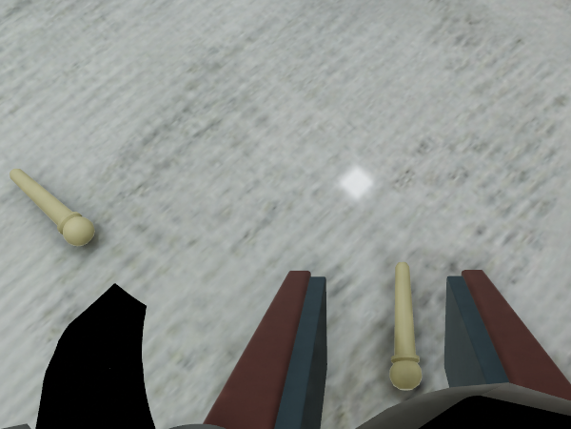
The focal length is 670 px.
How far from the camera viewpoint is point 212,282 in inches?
6.55

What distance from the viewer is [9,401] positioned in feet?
0.530

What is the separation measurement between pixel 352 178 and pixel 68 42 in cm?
9.2

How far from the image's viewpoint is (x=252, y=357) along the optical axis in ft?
0.308

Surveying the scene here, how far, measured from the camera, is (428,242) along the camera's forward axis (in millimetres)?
164

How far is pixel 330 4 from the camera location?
0.635 feet

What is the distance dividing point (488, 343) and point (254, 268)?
80 millimetres

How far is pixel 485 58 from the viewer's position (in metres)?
0.181

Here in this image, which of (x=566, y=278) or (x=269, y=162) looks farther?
(x=269, y=162)

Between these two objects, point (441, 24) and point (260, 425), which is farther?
point (441, 24)

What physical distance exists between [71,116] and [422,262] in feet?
0.335

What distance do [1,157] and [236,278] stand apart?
0.238 ft

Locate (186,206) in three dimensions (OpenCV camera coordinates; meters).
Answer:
(-0.025, -0.002, 0.175)

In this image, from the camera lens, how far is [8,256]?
17.5 centimetres

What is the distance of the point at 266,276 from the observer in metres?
0.165

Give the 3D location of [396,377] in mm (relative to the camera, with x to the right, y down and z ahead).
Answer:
(24, 36, 146)
